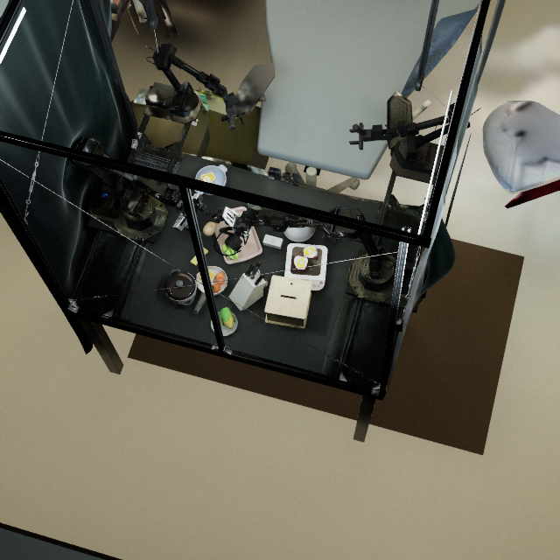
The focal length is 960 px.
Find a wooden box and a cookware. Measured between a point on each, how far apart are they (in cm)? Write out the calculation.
Wooden box: at (291, 293), depth ≈ 348.0 cm
Cookware: at (173, 294), depth ≈ 353.2 cm
Gap across the image ≈ 43.4 cm
Depth gap = 353.2 - 348.0 = 5.2 cm
Distance = √(gap across the image² + depth gap²) = √(43.4² + 5.2²) = 43.7 cm
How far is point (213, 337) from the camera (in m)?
3.54
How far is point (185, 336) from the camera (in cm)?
354.0
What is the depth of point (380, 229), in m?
2.27
